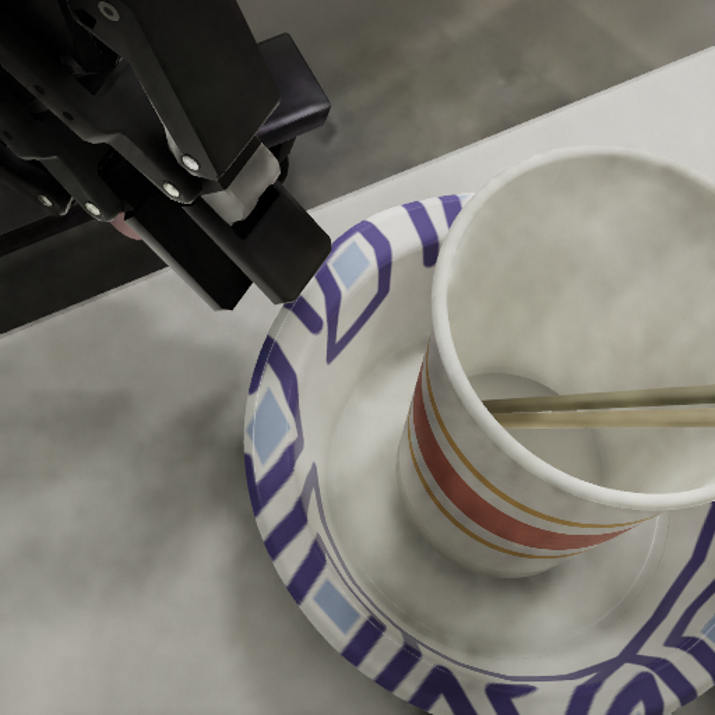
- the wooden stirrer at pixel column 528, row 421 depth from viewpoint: 496 mm.
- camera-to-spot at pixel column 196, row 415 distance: 534 mm.
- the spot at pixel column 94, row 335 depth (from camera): 536 mm.
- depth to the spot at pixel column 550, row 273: 498 mm.
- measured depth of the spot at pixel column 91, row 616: 507 mm.
